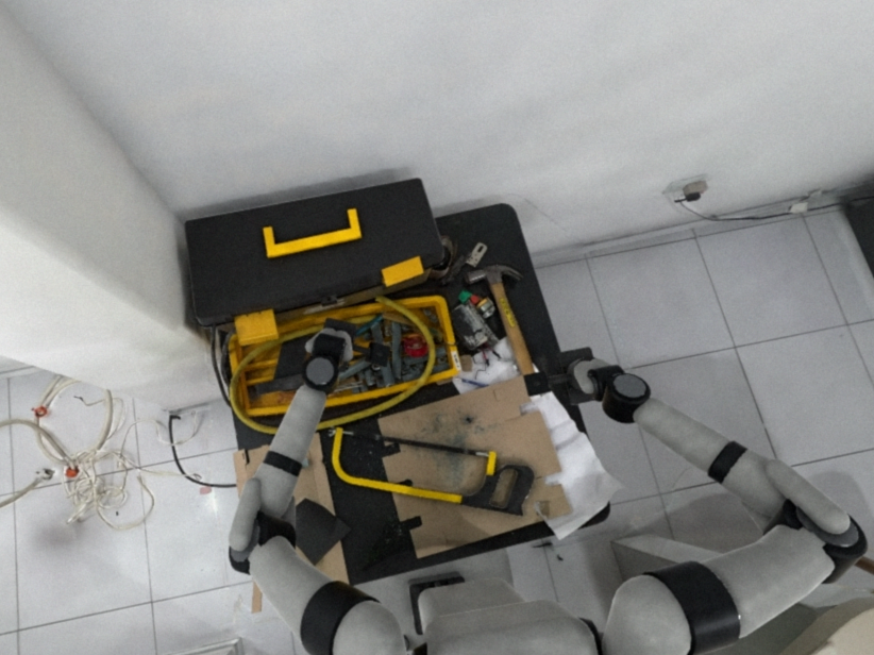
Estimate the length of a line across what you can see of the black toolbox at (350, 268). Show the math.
Actual size ≈ 49.7 cm
Edges: (196, 318), (441, 240)
Size in pixels = √((441 - 196)² + (318 - 240)²) = 257 px
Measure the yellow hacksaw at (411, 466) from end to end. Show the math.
Actual size ≈ 43.2 cm
Edges: (332, 452), (530, 488)
Size in pixels = √((530 - 332)² + (488 - 452)²) = 201 px
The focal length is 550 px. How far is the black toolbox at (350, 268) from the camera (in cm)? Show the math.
Distance from the camera = focal length × actual size / size in pixels = 550 × 49.7 / 257 = 106.4 cm
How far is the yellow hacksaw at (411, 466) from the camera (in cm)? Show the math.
Distance from the camera = focal length × actual size / size in pixels = 550 × 43.2 / 201 = 118.2 cm
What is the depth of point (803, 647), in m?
0.94
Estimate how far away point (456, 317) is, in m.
1.25
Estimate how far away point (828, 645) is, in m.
0.92
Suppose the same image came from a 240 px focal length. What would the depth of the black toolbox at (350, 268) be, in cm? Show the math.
Distance from the camera = focal length × actual size / size in pixels = 240 × 49.7 / 257 = 46.4 cm
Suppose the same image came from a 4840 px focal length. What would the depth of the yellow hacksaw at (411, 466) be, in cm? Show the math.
Distance from the camera = focal length × actual size / size in pixels = 4840 × 43.2 / 201 = 1040.2 cm
